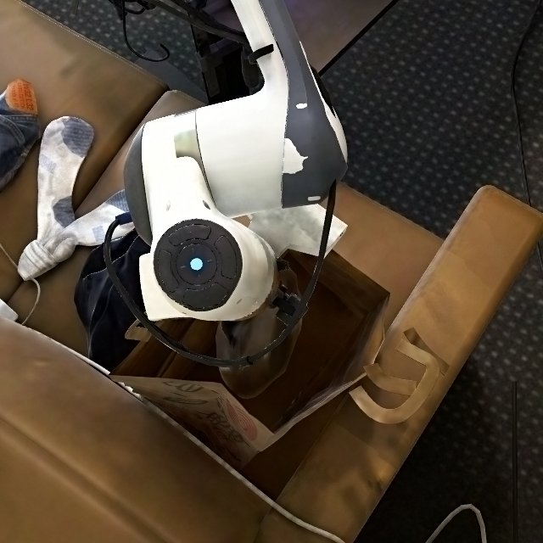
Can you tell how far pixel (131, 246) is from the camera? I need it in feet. About 4.5 ft
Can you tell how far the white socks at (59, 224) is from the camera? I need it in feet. About 5.0 ft
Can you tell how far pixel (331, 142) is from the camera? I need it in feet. About 2.4 ft
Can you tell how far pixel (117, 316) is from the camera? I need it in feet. About 4.5 ft
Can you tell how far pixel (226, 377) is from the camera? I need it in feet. About 3.8 ft
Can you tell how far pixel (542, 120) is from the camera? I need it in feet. About 6.7 ft
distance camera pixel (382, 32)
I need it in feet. About 7.0 ft
